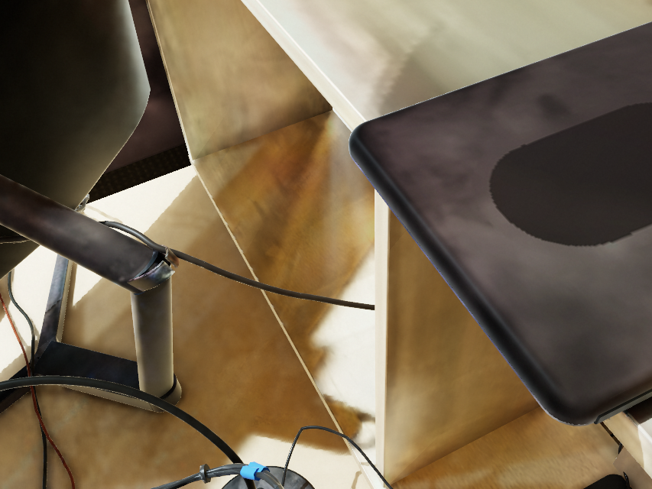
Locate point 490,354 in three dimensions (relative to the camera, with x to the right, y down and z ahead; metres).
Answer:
(0.145, 0.097, 0.591)

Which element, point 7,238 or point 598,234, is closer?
point 598,234

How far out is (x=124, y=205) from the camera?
1025 mm

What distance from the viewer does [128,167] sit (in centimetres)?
224.1

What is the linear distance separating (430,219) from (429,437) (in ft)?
1.404

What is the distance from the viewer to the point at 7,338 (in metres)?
0.874

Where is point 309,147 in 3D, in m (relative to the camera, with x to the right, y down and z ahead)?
(-0.027, -0.156, 1.066)

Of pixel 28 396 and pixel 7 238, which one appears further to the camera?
pixel 28 396

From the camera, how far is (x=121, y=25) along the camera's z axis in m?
0.811

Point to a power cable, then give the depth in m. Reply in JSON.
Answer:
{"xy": [270, 289], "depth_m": 0.628}

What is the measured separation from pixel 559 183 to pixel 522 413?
50.4 cm

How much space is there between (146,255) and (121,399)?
0.911 feet

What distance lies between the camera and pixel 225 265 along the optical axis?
3.063ft

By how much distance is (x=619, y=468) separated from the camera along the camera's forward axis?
69.3 centimetres

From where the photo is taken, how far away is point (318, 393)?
791mm

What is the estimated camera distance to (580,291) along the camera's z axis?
258 millimetres

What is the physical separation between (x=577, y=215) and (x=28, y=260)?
2.844 feet
